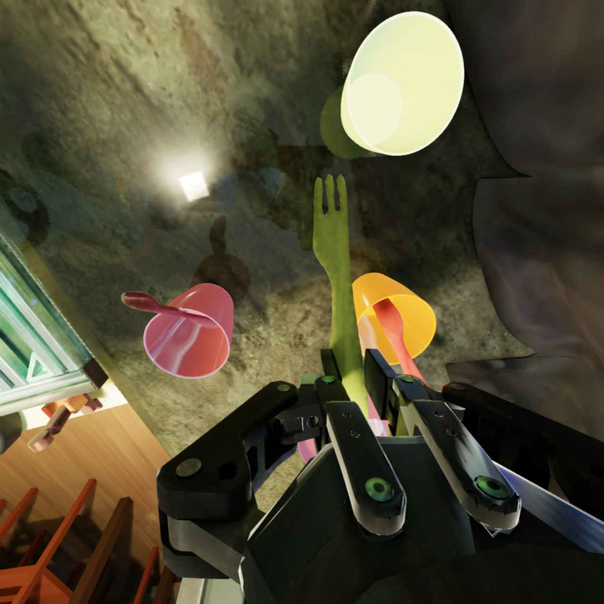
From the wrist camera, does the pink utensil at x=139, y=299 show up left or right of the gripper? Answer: left
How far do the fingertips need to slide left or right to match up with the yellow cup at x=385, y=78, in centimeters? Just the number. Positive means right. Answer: +5.1
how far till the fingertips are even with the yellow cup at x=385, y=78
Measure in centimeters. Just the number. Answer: 12.6
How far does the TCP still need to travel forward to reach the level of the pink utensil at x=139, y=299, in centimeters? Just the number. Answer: 3.6
